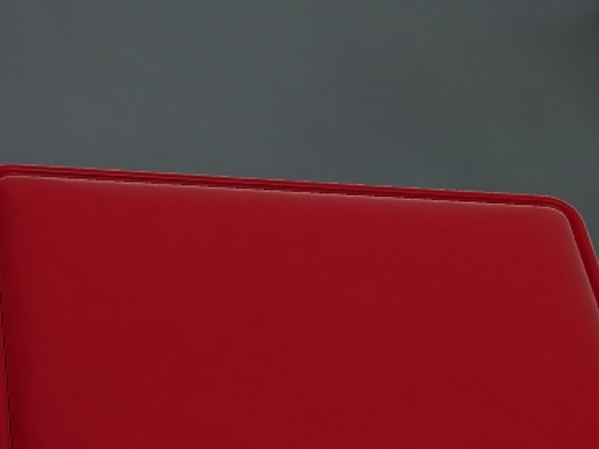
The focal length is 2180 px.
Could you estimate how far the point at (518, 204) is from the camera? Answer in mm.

369

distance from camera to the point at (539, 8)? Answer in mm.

541

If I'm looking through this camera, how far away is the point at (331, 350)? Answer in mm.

326

